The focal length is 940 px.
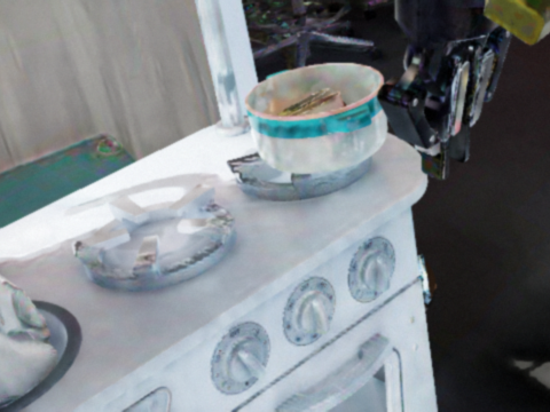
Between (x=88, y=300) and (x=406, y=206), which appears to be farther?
(x=406, y=206)

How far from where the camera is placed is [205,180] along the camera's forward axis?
0.91 metres

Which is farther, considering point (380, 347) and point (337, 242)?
point (380, 347)

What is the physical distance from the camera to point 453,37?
62.7cm

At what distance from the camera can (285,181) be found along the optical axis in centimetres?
87.7

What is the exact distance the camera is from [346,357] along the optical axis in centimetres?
81.3

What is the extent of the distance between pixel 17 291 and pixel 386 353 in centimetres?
31.5

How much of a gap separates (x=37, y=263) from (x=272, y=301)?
22.2cm

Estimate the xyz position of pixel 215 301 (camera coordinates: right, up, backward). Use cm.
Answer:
(-4.5, -7.2, -71.5)

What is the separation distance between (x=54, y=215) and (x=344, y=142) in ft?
0.97

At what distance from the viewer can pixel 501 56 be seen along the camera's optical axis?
70.9 centimetres

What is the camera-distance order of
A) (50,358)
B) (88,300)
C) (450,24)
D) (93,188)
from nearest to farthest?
(450,24) → (50,358) → (88,300) → (93,188)

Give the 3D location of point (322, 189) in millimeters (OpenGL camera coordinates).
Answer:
(42, 15, -836)

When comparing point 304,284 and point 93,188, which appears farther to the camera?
point 93,188

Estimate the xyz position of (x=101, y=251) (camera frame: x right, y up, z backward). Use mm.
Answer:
(-143, -37, -781)

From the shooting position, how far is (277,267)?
743 mm

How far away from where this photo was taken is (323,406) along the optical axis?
30.24 inches

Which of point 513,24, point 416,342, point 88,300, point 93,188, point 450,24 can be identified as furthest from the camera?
point 93,188

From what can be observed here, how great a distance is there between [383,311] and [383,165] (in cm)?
13.7

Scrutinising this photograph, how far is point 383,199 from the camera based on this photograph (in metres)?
0.81

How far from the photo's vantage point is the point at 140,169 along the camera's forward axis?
0.96 metres

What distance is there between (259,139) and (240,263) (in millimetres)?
125

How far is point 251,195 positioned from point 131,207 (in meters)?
0.11
